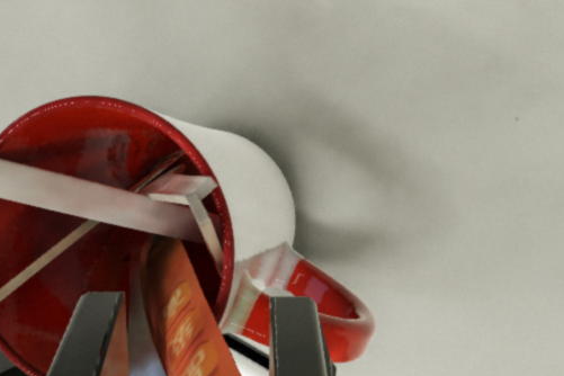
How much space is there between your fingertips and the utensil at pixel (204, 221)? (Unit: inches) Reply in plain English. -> The distance from the fingertips to the utensil at pixel (204, 221) is 2.6 in.
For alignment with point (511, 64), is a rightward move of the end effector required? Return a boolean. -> true
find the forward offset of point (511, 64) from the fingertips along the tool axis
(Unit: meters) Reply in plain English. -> The gripper's remaining advance to be level with point (511, 64) is 0.192 m.
